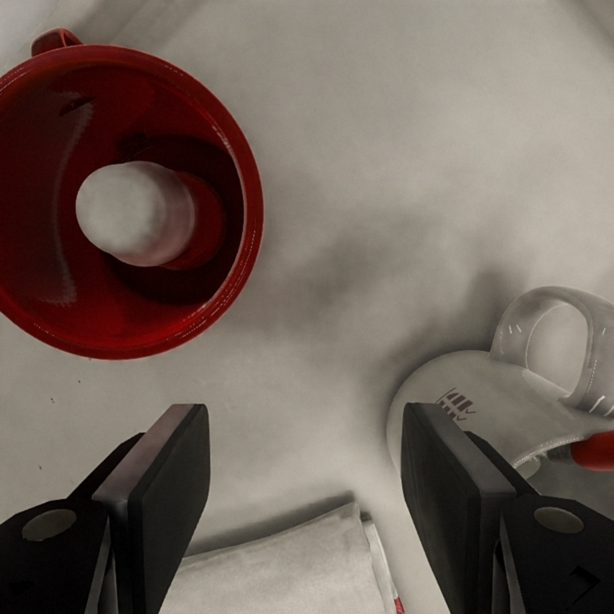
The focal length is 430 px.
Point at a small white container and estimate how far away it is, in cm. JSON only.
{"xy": [185, 216], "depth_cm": 15.1}
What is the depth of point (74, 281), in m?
0.17
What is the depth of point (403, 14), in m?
0.20
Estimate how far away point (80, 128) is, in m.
0.16
